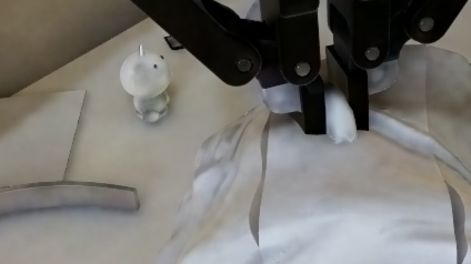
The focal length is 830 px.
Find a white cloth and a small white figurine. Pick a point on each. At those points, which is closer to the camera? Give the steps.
White cloth: at (329, 233), depth: about 23.8 cm
Small white figurine: at (152, 72), depth: about 75.0 cm
Comparison: 23.8 < 75.0
Answer: white cloth
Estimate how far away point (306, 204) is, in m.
0.245
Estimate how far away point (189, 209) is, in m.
0.355
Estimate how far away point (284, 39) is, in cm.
24.6
